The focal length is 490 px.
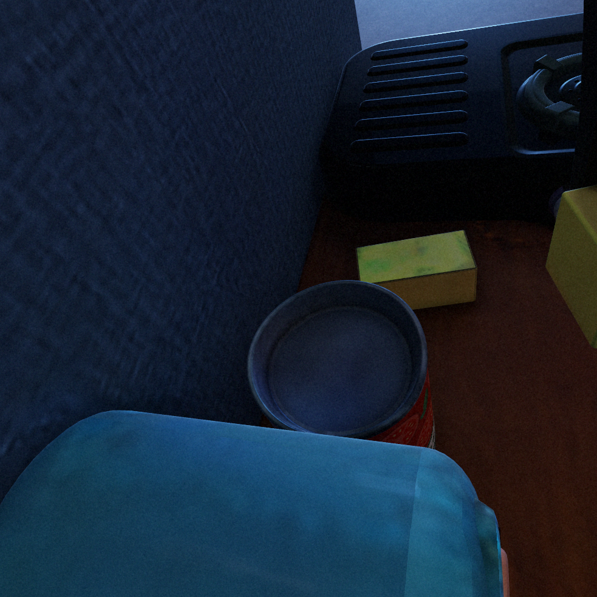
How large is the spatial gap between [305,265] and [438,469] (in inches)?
9.32

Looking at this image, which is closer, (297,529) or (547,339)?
(297,529)

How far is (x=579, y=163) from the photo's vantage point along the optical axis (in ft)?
0.392

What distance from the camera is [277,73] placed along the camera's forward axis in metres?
0.276

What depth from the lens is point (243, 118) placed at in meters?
0.237

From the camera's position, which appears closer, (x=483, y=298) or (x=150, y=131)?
(x=150, y=131)

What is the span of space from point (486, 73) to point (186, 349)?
28.4 centimetres

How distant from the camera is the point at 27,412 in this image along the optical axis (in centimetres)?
12.6

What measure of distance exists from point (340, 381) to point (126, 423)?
9.1 centimetres

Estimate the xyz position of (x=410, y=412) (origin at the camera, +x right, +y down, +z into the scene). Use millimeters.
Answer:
(37, 38, 170)

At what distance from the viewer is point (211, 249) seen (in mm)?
214

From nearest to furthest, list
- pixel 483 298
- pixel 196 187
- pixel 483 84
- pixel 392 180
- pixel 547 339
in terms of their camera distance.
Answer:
pixel 196 187, pixel 547 339, pixel 483 298, pixel 392 180, pixel 483 84

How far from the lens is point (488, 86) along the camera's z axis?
326 millimetres

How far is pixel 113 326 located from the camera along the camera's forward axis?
155mm

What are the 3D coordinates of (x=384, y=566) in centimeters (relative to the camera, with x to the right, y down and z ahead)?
(1.3, 4.0, 7.8)

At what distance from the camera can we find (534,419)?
9.25 inches

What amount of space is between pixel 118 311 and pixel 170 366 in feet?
0.126
